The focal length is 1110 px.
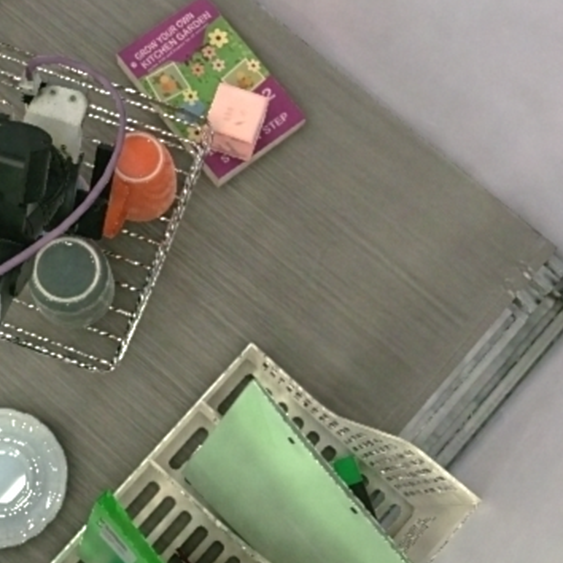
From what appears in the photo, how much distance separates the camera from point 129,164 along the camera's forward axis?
1180 mm

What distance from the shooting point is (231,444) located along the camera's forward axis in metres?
1.086

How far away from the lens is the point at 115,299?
127.7 centimetres

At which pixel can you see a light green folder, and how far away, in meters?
[323, 516], 1.016 meters

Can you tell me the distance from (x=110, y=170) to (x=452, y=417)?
0.607 m

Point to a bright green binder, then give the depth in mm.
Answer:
[100,552], 1063 mm

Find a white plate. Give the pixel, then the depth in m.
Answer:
[5,484], 1.216 m

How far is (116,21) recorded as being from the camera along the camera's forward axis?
1.355 meters

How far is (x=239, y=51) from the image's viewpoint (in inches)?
52.41

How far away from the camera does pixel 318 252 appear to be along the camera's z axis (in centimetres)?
130.9

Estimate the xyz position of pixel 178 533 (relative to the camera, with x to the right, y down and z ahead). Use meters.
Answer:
(-0.113, 0.277, 1.224)

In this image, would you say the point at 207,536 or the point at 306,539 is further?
the point at 207,536

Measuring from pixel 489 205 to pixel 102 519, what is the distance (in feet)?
2.076

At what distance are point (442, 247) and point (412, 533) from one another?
0.348m

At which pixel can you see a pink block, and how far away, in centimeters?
(234, 107), 125.0 centimeters

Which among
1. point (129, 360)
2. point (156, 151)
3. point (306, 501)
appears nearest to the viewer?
point (306, 501)

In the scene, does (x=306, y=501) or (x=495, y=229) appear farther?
(x=495, y=229)

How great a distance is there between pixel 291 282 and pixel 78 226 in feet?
0.946

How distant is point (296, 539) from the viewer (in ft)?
3.632

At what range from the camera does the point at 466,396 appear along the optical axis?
4.337 ft

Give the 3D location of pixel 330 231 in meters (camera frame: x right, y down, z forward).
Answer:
(0.057, -0.059, 1.316)
